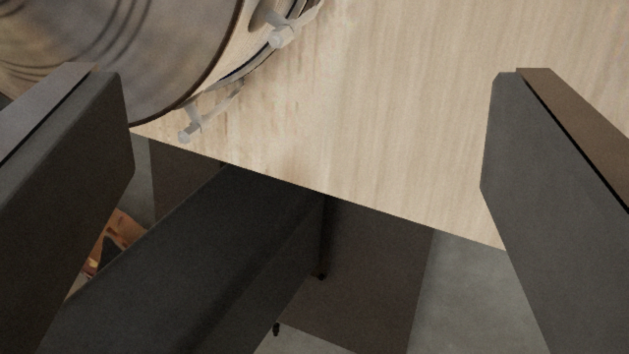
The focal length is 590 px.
sensor-to-spot at (x=28, y=91) distance: 6 cm
camera-to-spot at (x=285, y=276) distance: 80 cm
range to the spot at (x=51, y=94): 6 cm
nearer item, the spot at (x=524, y=34) vs the spot at (x=432, y=174): the spot at (x=524, y=34)
the spot at (x=55, y=88) camera range: 7 cm
the spot at (x=432, y=174)–the spot at (x=514, y=86) distance: 31 cm
